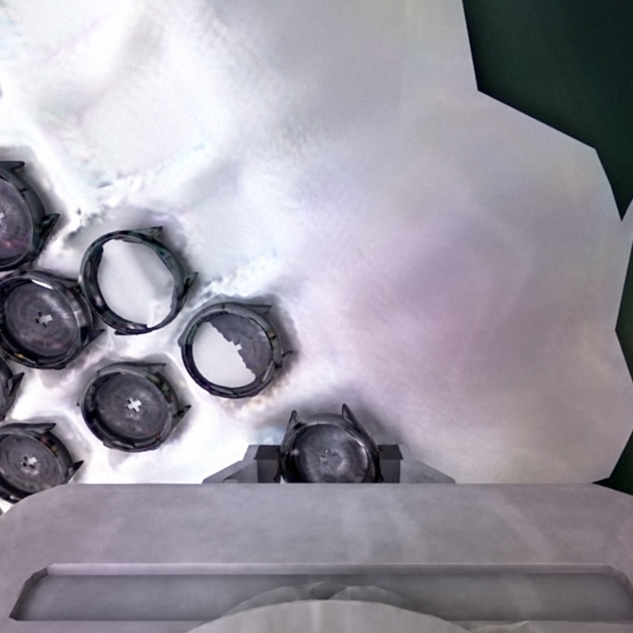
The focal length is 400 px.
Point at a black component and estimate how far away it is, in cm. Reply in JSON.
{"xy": [312, 445], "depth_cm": 18.4}
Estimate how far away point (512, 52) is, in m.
0.165
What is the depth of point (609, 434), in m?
0.194
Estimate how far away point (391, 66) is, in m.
0.152
